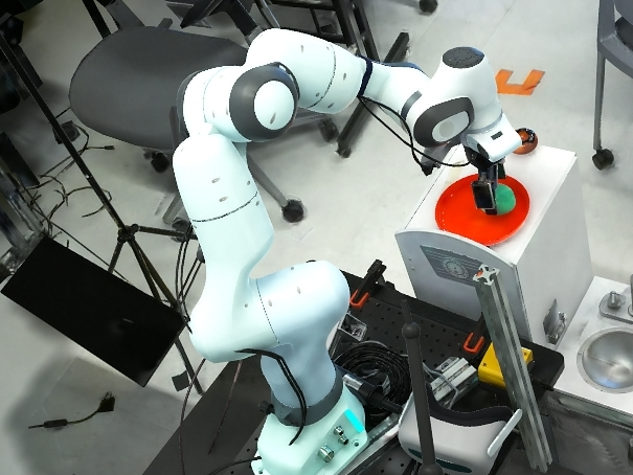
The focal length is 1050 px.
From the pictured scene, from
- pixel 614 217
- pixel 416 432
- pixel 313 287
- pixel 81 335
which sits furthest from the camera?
pixel 614 217

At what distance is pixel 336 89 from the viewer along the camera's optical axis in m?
1.596

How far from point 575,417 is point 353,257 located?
108.1 cm

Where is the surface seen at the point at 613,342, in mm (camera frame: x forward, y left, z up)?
(2218, -631, -223)

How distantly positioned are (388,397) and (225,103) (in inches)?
27.06

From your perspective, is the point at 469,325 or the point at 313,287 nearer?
the point at 313,287

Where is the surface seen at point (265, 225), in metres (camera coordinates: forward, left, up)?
(1.545, 0.076, 0.018)

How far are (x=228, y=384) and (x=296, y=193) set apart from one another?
1.418 m

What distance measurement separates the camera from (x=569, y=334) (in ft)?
7.326

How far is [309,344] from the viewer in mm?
1620

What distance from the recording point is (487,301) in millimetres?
1528

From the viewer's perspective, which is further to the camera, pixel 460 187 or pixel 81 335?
pixel 81 335

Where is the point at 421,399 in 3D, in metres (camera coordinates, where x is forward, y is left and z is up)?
(1.529, -0.153, -0.236)

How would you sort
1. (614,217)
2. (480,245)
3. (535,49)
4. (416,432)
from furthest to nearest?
(535,49) > (614,217) > (480,245) > (416,432)

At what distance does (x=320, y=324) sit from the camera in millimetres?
1594

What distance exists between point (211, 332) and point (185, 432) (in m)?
0.504

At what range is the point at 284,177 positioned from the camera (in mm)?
3475

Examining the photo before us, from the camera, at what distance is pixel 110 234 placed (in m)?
3.532

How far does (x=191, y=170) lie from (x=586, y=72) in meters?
2.226

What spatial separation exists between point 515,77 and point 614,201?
2.166 ft

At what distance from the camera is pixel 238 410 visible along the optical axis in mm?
2016

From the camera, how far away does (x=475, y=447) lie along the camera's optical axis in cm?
167.1

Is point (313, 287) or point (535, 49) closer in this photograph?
point (313, 287)
